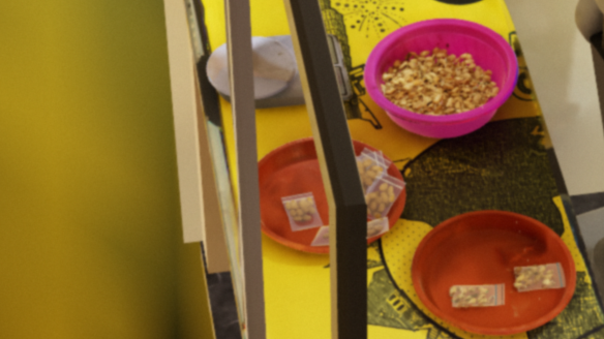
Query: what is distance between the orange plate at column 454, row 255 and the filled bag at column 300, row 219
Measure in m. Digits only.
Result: 0.25
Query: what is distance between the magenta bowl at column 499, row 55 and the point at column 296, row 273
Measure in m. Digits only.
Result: 0.54
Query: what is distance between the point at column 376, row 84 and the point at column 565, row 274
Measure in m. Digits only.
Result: 0.47
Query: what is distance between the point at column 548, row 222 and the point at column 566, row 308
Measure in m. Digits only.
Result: 0.18
